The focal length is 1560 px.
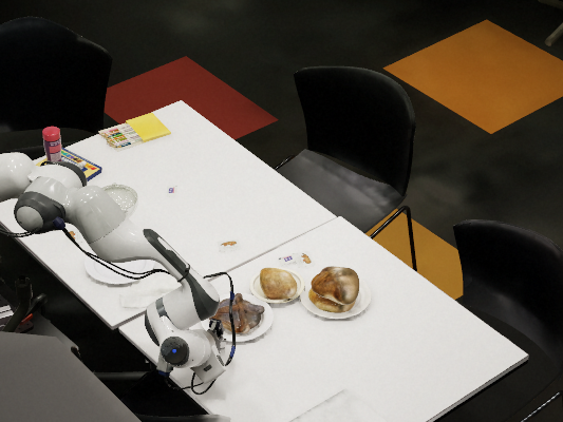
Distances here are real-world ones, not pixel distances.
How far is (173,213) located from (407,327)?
0.79 meters

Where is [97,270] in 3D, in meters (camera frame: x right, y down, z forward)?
(-0.492, 0.160, 4.192)

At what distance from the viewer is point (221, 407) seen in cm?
378.0

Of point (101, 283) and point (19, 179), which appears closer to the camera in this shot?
point (19, 179)

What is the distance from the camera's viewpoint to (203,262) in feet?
13.86

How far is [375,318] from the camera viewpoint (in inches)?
159.24

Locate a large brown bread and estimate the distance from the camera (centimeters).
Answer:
(339, 291), 400.5 centimeters

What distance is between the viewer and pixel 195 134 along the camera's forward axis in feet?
15.46

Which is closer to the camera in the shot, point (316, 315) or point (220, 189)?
point (316, 315)

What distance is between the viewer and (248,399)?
3803 mm

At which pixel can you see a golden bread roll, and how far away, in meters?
(280, 285), 4.055 meters

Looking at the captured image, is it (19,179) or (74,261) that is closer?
(19,179)

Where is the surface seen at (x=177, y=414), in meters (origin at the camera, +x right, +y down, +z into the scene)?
(-0.274, 0.538, 4.140)

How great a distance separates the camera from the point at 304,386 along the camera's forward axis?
12.597 ft

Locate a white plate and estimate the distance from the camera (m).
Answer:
(364, 298), 4.094 m

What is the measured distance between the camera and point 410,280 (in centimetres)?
416.8

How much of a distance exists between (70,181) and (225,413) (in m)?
0.67

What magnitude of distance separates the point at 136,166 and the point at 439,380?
121.9cm

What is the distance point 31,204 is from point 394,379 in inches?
39.51

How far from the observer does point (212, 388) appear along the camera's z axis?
3.83m
